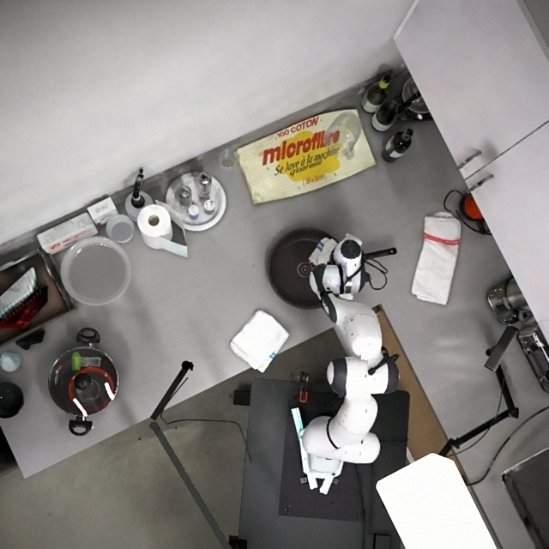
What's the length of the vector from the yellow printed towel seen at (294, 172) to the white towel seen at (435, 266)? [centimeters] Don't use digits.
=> sixty-six centimetres
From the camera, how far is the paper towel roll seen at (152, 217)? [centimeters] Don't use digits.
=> two hundred eighty-five centimetres
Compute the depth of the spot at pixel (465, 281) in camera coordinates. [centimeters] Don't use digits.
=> three hundred seventeen centimetres
